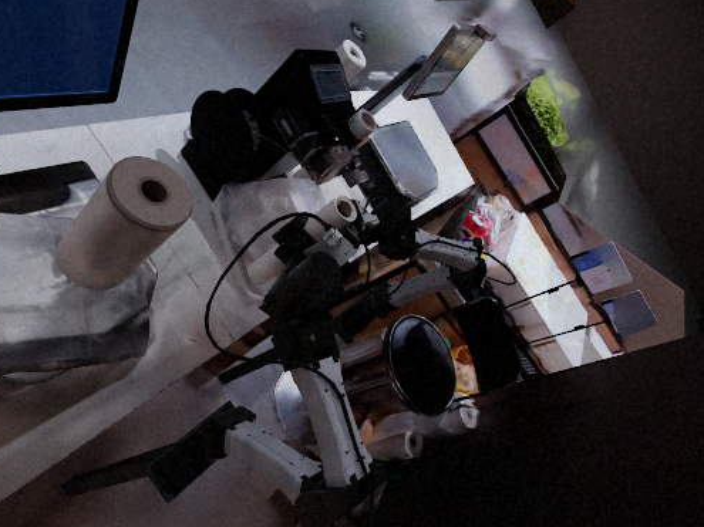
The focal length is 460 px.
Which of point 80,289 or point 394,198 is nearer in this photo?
point 80,289

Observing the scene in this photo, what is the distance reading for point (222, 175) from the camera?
120.9 cm

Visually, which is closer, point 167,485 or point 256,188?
point 167,485

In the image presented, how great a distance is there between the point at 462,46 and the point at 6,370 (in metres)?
1.479

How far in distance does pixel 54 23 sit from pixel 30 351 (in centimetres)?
46.0

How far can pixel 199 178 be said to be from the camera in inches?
49.90

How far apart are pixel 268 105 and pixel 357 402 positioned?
163.1cm

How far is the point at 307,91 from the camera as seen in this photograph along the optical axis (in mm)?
1087

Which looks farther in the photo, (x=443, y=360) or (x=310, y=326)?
(x=443, y=360)

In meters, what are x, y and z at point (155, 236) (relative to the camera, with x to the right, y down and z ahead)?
(-0.276, -0.033, 0.695)

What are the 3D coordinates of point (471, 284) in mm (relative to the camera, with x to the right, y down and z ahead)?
(316, 63, 1165)

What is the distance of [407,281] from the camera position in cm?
126.8

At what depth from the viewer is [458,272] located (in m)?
1.172

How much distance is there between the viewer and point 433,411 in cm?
163.2

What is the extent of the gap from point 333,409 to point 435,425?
1370 millimetres

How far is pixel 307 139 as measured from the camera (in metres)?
1.077

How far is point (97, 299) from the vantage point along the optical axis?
82.8 centimetres
